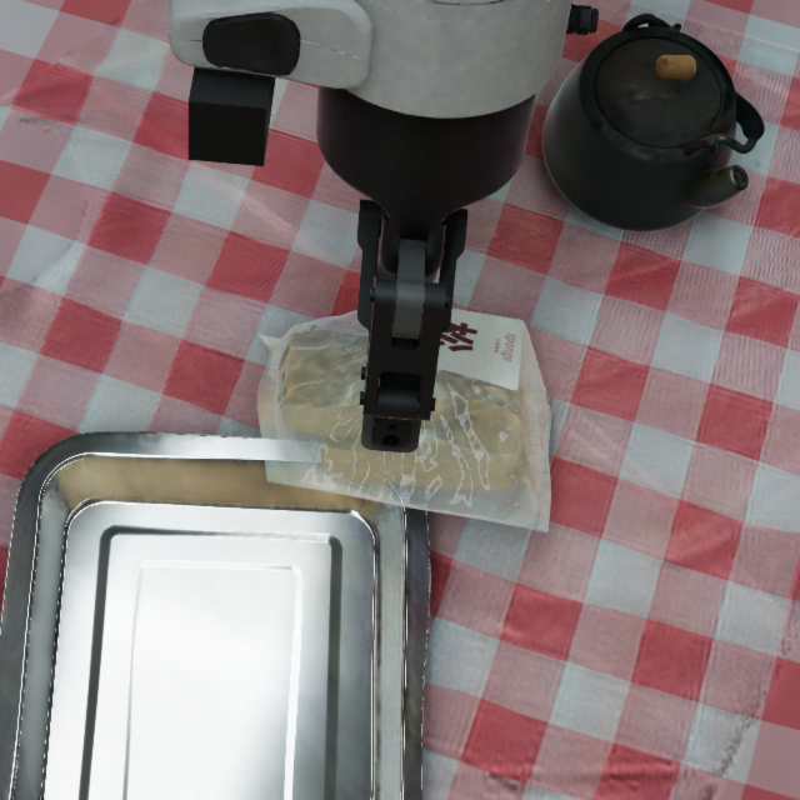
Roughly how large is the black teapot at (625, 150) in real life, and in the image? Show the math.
Real span: about 9.8 cm
Endpoints: (563, 197), (728, 73)
Span in the image = sqrt((728 - 563)^2 + (197 - 73)^2) = 206 px
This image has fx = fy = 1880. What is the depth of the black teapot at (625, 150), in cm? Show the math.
Distance from the camera = focal length * real span / span in the image = 1880 * 9.8 / 206 = 89.4 cm
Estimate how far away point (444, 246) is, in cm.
67.9
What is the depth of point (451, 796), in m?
0.812
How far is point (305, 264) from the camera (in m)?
0.904
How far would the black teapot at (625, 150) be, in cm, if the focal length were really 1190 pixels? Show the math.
Distance from the camera = focal length * real span / span in the image = 1190 * 9.8 / 206 = 56.6 cm
